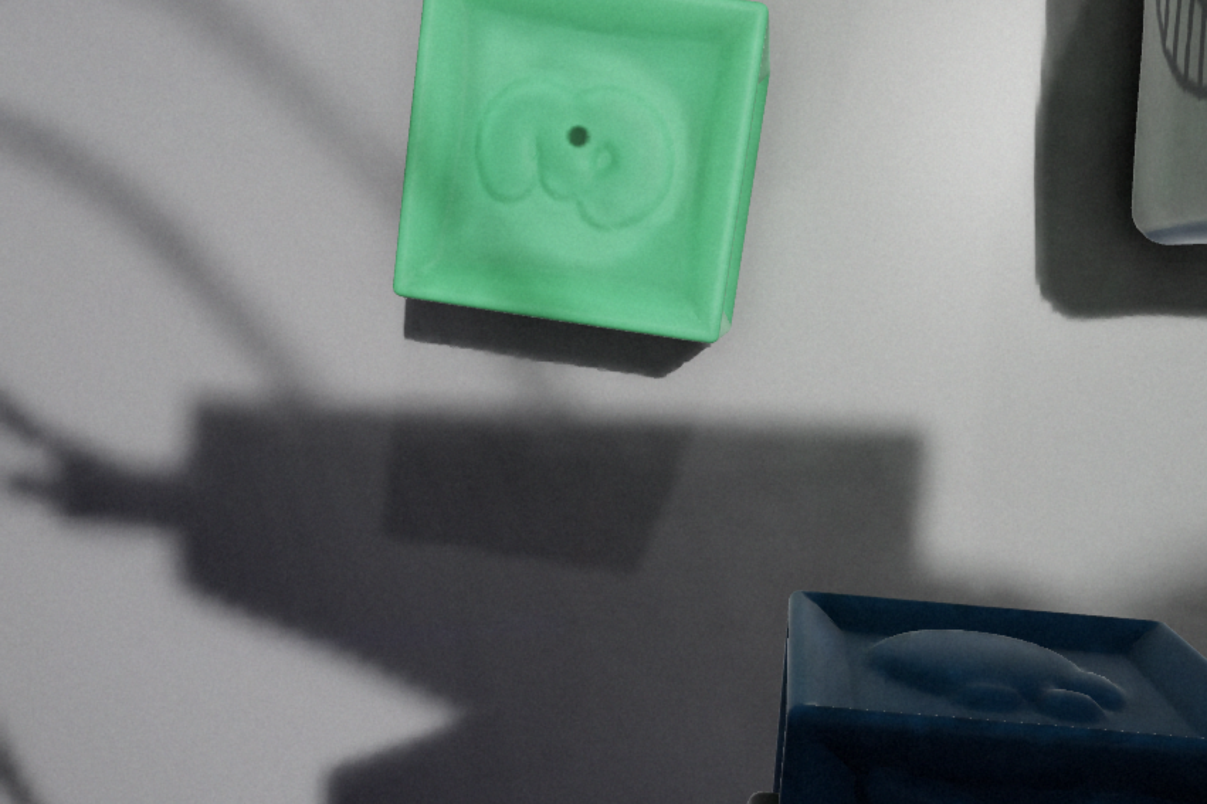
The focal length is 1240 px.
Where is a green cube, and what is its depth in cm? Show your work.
Position in the image: (590, 170)
Edge pixels: (410, 126), (754, 175)
Size in pixels = √((754 - 410)² + (175 - 126)²) = 347 px
Actual size ≈ 5.6 cm
Depth = focal length · actual size / size in pixels = 1240 · 5.6 / 347 = 20.0 cm
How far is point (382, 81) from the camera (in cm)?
25.0
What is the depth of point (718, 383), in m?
0.26
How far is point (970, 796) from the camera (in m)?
0.13
